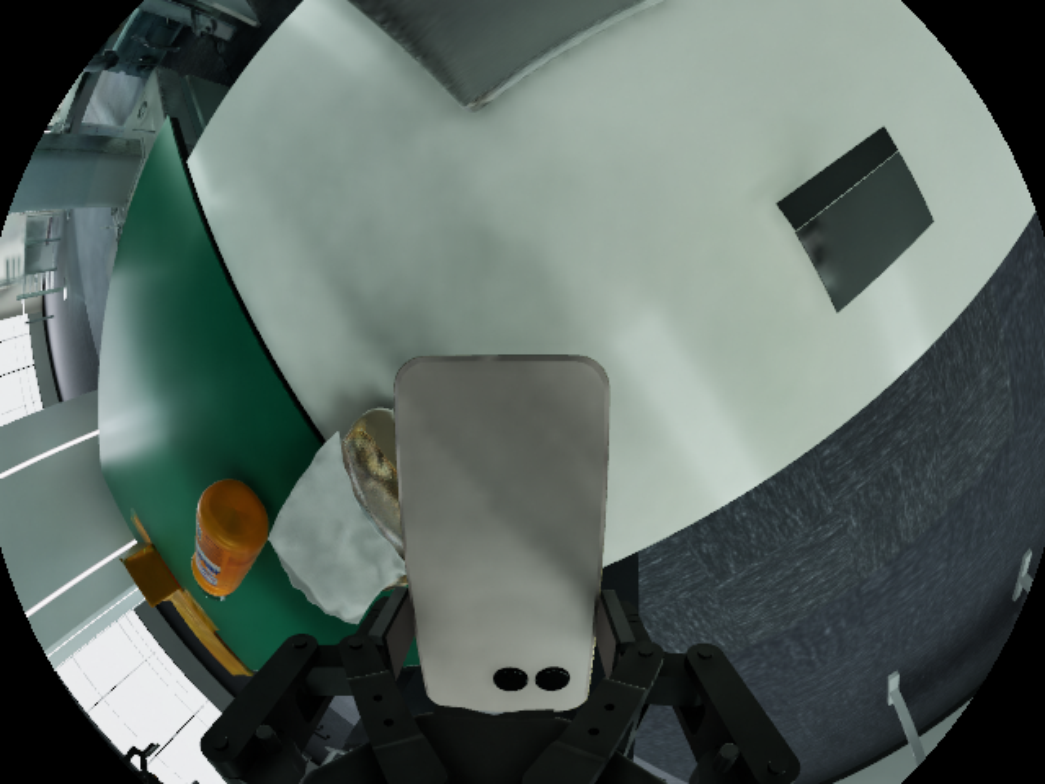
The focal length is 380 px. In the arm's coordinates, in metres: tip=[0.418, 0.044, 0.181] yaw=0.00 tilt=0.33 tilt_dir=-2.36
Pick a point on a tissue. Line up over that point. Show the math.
Tissue: pixel (329, 534)
Where the gripper would land: (551, 482)
Gap right in the picture ≈ -0.161 m
Gap up in the picture ≈ -0.049 m
Picture right, in the arm's axes = (cos(yaw), sin(yaw)) = (cos(0.00), sin(0.00)) = (1.000, 0.000)
Picture up, in the arm's axes = (-sin(yaw), cos(yaw)) = (0.000, 1.000)
Move = gap right × picture right + gap up × picture up = -0.161 × (1.000, 0.000) + (-0.049) × (0.000, 1.000) = (-0.161, -0.049) m
Target = tip + move = (0.418, 0.044) + (-0.161, -0.049) = (0.257, -0.005) m
Length of the move = √((-0.161)² + (-0.049)²) = 0.168 m
Lined up before the move (within 0.02 m)? 0.168 ≥ 0.02, so no
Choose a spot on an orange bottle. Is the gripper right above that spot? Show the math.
Orange bottle: pixel (226, 544)
Where the gripper would land: (551, 482)
Gap right in the picture ≈ -0.302 m
Gap up in the picture ≈ -0.093 m
Picture right, in the arm's axes = (cos(yaw), sin(yaw)) = (cos(0.00), sin(0.00)) = (1.000, 0.000)
Picture up, in the arm's axes = (-sin(yaw), cos(yaw)) = (0.000, 1.000)
Move = gap right × picture right + gap up × picture up = -0.302 × (1.000, 0.000) + (-0.093) × (0.000, 1.000) = (-0.302, -0.093) m
Target = tip + move = (0.418, 0.044) + (-0.302, -0.093) = (0.116, -0.049) m
Length of the move = √((-0.302)² + (-0.093)²) = 0.316 m
Lined up (within 0.02 m)? 0.316 ≥ 0.02, so no
